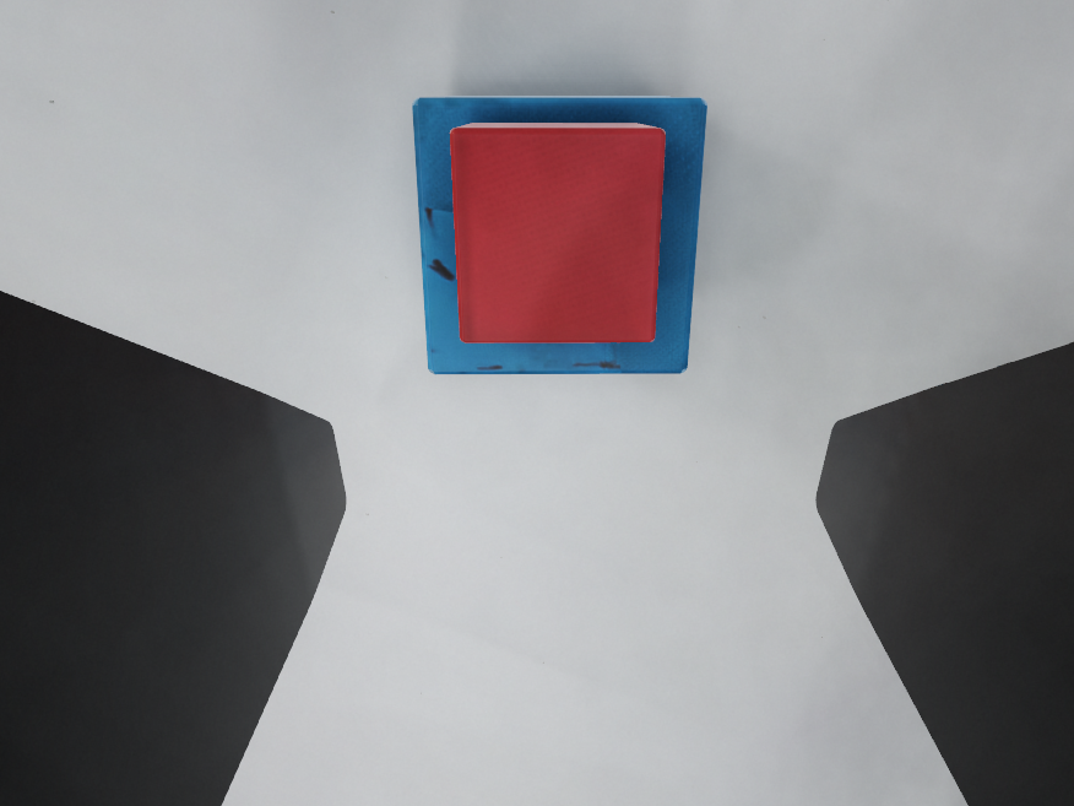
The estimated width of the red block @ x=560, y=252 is 3 centimetres.
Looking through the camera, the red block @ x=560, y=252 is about 10 centimetres away.
